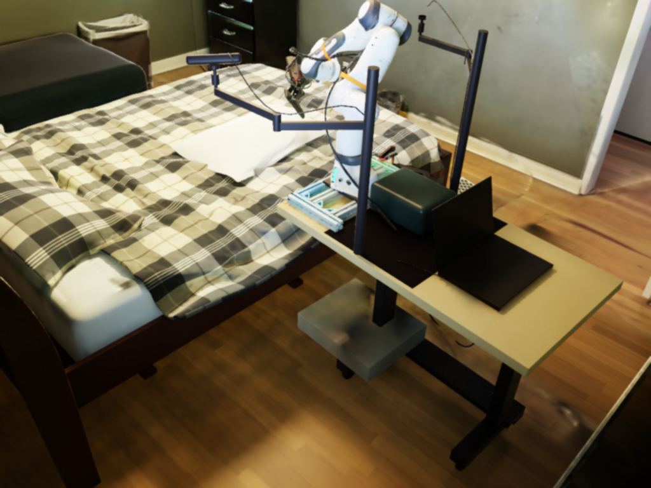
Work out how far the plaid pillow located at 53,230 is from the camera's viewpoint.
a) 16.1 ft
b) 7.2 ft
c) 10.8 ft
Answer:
b) 7.2 ft
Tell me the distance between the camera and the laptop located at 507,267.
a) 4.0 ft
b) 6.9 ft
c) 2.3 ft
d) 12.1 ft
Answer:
b) 6.9 ft
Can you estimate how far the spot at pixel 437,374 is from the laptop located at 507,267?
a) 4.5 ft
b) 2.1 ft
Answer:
b) 2.1 ft
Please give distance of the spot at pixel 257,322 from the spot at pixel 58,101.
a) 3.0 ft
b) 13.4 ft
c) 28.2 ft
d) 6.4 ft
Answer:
d) 6.4 ft
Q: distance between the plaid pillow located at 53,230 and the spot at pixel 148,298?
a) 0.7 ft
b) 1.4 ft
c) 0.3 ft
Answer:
b) 1.4 ft
